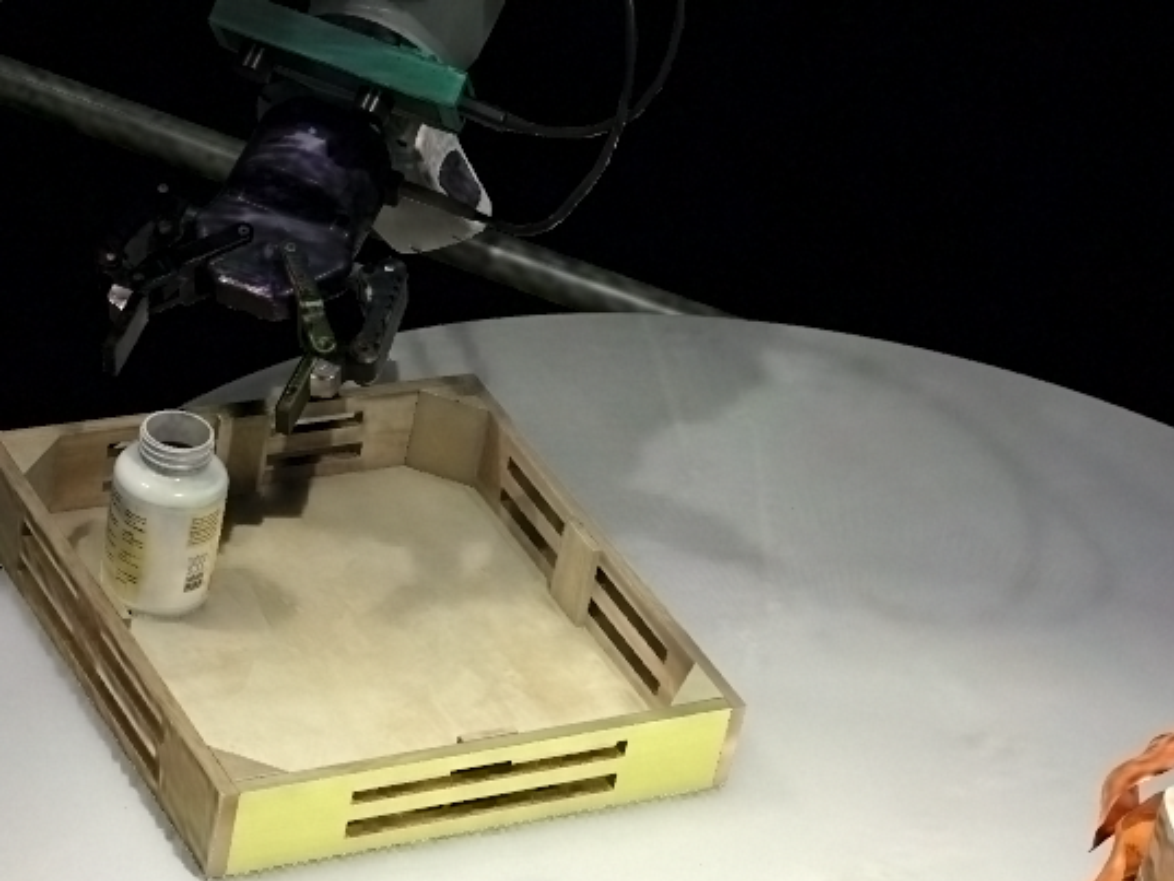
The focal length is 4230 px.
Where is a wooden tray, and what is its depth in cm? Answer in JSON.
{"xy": [407, 554], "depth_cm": 218.7}
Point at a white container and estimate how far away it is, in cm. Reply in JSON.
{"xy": [165, 578], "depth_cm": 208.1}
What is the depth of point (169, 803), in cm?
196.9
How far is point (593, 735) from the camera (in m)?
2.01
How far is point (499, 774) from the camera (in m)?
2.00
